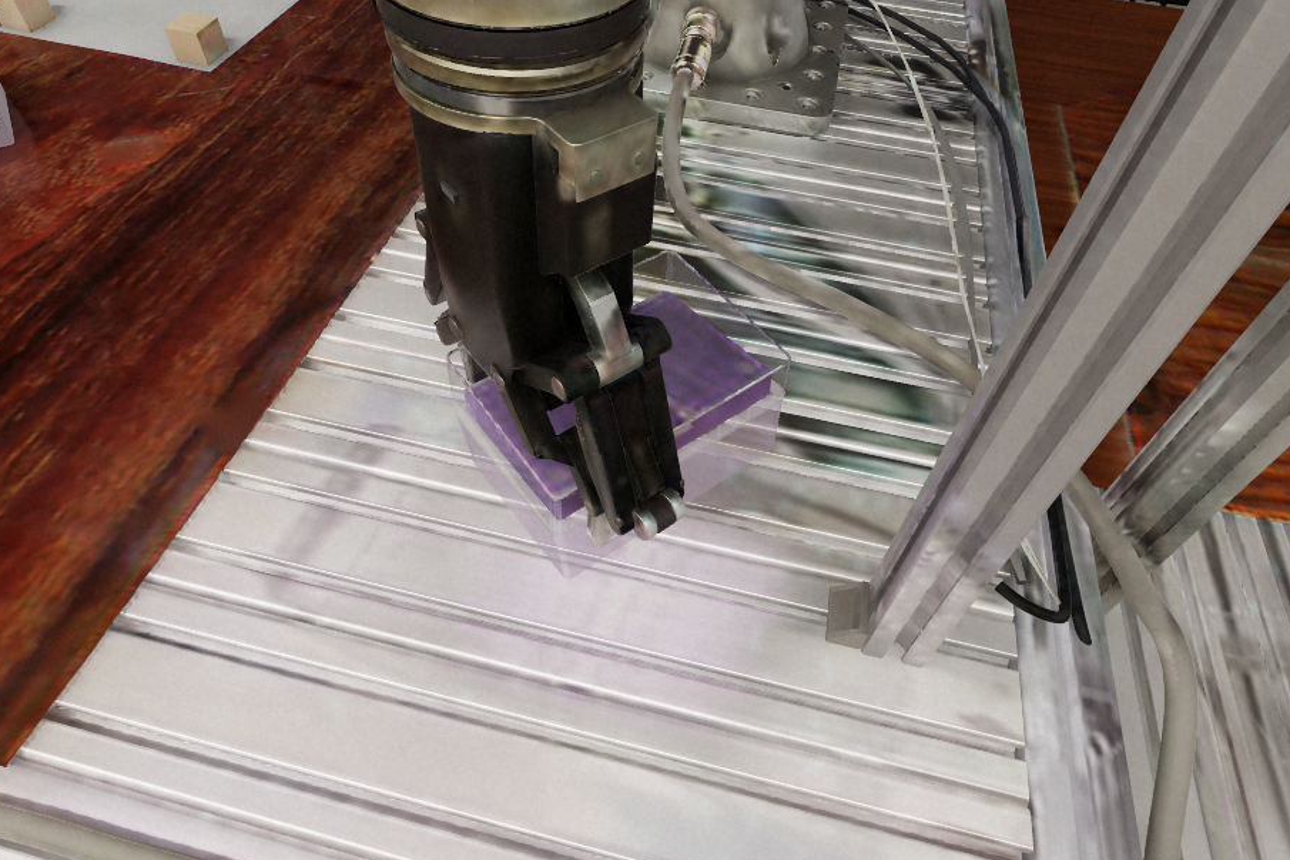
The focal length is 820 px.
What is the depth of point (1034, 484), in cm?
26.2
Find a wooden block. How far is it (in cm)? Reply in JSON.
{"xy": [204, 43], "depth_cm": 67.3}
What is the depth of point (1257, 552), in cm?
53.4
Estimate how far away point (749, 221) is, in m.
0.587
